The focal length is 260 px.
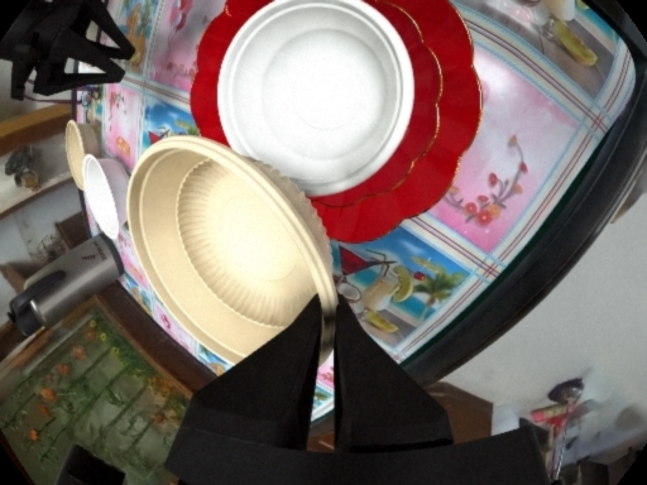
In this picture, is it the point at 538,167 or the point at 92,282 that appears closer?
the point at 538,167

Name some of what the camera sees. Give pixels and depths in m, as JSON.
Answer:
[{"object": "gray thermos flask", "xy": [68, 270], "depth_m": 0.383}, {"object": "white bowl", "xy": [106, 202], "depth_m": 0.375}]

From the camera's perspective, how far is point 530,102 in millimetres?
120

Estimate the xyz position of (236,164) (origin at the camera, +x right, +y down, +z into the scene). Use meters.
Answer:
(-0.029, -0.026, 0.082)

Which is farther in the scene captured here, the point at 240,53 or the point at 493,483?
the point at 240,53

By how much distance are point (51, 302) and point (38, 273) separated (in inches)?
3.11

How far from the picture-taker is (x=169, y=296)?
167 millimetres

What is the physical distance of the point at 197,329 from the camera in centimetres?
16.9

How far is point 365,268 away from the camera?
0.778 ft

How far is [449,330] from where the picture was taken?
0.231 m

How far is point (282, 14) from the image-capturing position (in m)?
0.121

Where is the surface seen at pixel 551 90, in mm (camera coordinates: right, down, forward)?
(153, -102, 107)

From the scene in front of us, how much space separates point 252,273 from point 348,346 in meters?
0.127

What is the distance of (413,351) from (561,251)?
0.184m

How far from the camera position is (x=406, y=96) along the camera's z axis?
0.116 m

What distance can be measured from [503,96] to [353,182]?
0.123 metres

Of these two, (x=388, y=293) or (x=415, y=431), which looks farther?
(x=388, y=293)

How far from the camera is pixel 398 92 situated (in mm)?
122
